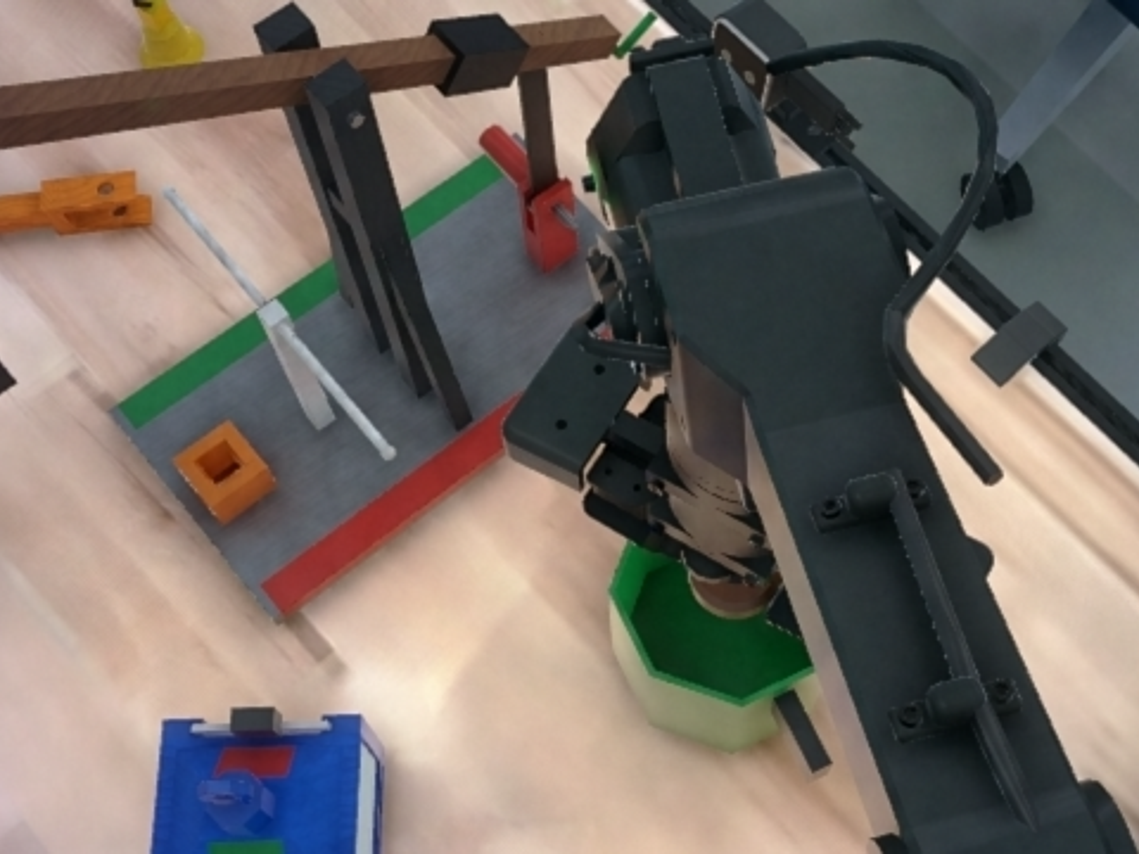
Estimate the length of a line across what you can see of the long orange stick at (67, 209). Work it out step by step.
Real span ≈ 3.1 cm
Endpoints: (64, 178), (71, 234)
Apparent span = √((71 - 64)² + (234 - 178)²) = 56 px
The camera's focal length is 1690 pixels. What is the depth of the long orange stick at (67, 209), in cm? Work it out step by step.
Depth = focal length · real span / apparent span = 1690 · 3.1 / 56 = 93.6 cm
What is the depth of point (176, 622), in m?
0.81
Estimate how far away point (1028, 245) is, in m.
1.87
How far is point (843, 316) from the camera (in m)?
0.43
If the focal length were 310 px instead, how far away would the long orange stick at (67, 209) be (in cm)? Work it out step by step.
Depth = focal length · real span / apparent span = 310 · 3.1 / 56 = 17.2 cm
